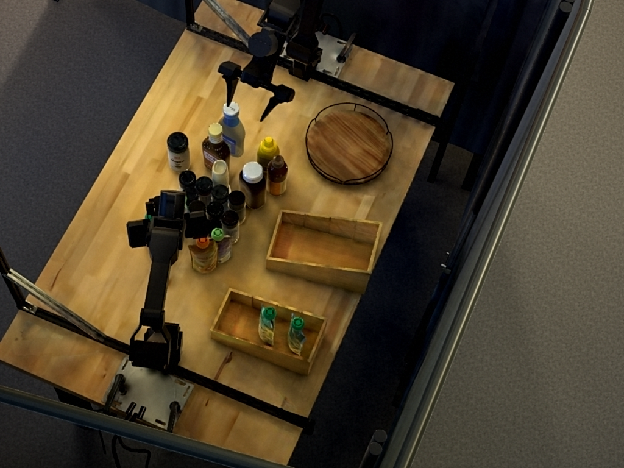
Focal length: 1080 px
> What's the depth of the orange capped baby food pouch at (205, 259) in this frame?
2.68 m
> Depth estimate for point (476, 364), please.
3.54 m
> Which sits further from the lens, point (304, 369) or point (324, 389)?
Point (324, 389)
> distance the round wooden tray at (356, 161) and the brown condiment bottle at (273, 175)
0.26 m
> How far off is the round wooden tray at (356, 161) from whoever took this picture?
2.89 m
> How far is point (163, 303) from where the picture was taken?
2.27 m
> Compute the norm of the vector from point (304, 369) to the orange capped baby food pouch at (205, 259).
0.37 m
